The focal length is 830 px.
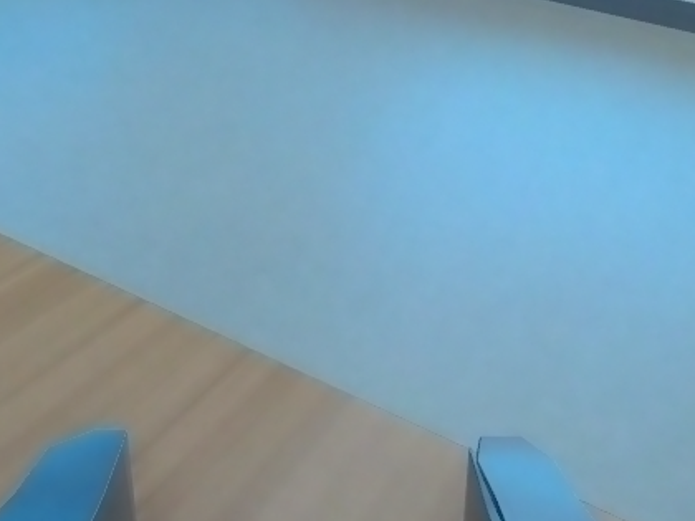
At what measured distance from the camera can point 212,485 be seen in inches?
6.32

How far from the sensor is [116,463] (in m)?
0.12

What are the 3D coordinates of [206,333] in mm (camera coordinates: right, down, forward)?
(-35, 17, 199)

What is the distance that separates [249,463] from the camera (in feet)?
0.55

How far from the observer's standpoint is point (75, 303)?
0.667 ft

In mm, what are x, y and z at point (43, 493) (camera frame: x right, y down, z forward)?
(-42, 32, 113)

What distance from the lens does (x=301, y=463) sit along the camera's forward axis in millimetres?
168

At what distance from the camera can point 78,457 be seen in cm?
12.1

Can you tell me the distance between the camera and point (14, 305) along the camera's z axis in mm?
200

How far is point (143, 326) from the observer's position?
0.20 metres

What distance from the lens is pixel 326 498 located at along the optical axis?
16.1cm
